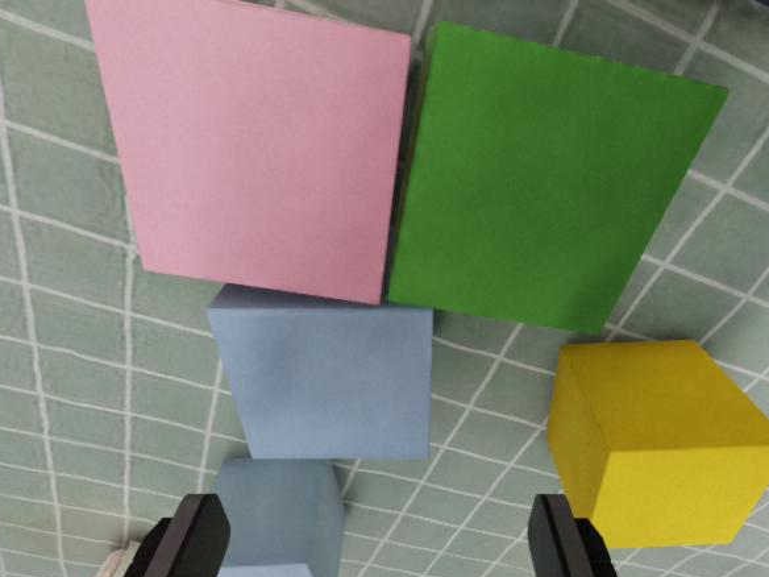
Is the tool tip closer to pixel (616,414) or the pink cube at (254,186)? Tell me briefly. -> The pink cube at (254,186) — that one's closer.
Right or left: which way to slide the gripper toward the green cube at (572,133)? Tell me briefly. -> From what I can see, right.
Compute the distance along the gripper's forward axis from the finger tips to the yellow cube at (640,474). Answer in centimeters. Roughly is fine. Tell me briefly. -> 3 cm along the approach axis.
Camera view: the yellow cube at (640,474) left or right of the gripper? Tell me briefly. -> right
